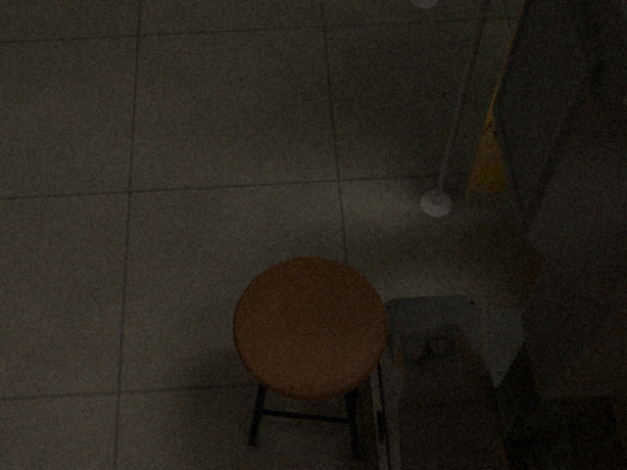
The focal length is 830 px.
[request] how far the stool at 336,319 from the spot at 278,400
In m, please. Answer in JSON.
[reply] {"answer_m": 0.48}
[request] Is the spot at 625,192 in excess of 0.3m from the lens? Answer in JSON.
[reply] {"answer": true}
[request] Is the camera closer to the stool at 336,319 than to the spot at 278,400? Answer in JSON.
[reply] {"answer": true}
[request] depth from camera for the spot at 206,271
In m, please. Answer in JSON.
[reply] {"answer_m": 2.24}
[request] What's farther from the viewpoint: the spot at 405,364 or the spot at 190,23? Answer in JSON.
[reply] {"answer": "spot at 190,23"}
